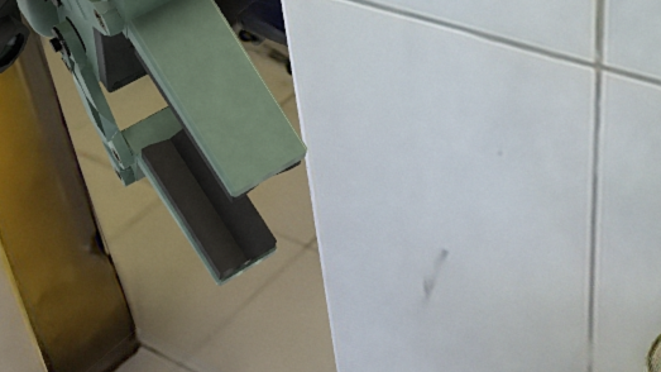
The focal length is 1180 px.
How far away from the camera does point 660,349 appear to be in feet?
2.450

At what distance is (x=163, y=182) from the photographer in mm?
386

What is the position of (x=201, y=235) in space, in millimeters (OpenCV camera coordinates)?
(-41, 16, 382)

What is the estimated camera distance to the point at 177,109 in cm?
30.3

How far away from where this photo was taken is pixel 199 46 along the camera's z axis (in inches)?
12.00

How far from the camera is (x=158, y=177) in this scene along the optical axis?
1.269ft

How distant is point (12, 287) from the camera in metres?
1.777

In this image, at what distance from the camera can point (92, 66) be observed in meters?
0.380

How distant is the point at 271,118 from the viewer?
303 mm

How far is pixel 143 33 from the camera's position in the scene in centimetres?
30.3
